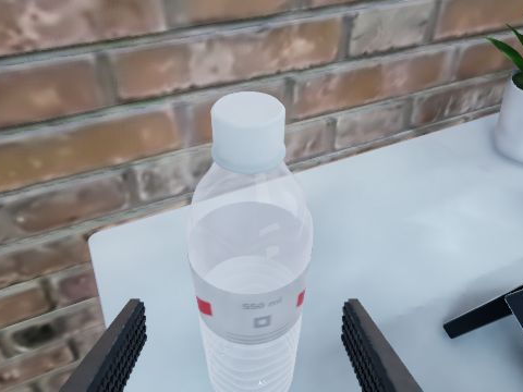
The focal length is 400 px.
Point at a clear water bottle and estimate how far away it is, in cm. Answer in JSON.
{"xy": [254, 221], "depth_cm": 17.4}
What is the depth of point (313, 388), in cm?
30.3
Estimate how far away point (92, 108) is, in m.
0.357
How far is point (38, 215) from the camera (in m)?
0.397
